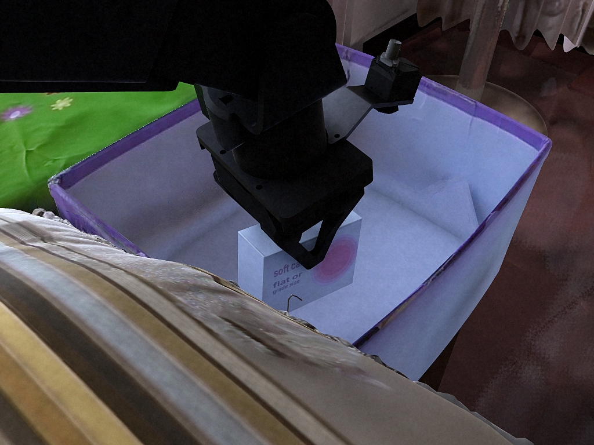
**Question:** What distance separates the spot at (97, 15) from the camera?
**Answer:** 19.8 centimeters

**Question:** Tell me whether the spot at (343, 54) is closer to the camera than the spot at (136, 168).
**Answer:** No

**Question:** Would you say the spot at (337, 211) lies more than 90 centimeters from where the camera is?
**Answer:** No

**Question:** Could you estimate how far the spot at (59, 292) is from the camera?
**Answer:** 22.6 centimeters

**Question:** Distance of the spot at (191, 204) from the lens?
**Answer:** 56.1 centimeters

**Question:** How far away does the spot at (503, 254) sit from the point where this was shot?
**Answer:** 54.9 centimeters

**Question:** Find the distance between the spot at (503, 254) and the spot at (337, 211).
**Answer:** 23.3 centimeters

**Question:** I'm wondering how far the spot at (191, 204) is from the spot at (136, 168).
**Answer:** 8.5 centimeters

